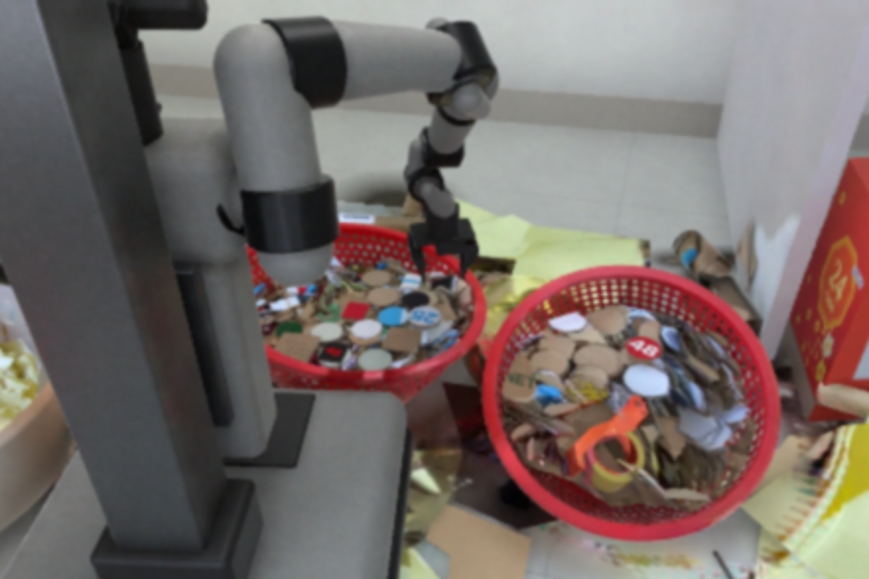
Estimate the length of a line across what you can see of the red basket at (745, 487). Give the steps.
True span ≈ 44.6 cm
Edge pixels: (482, 403), (780, 403)
Span in pixels = 780 - 482 = 298 px
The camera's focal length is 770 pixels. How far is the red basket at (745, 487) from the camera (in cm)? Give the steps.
Distance = focal length · true span / span in pixels = 770 · 44.6 / 298 = 115.2 cm
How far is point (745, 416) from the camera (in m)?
1.173
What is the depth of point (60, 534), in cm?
98.0
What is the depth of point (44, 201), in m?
0.603
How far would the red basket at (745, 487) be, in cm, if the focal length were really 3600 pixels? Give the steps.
Distance = focal length · true span / span in pixels = 3600 · 44.6 / 298 = 538.8 cm
